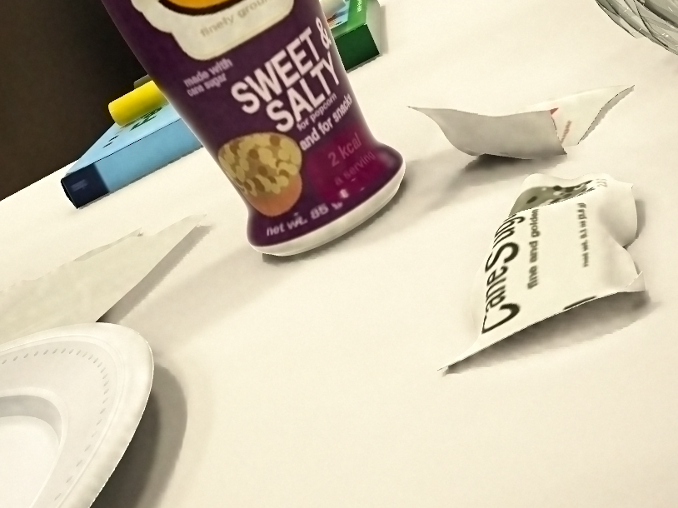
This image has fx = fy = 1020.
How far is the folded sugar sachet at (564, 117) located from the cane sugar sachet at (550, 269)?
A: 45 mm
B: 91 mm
B
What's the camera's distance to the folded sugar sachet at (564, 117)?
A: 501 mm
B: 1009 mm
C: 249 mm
C
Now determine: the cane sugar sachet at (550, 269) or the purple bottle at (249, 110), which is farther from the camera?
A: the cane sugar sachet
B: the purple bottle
B
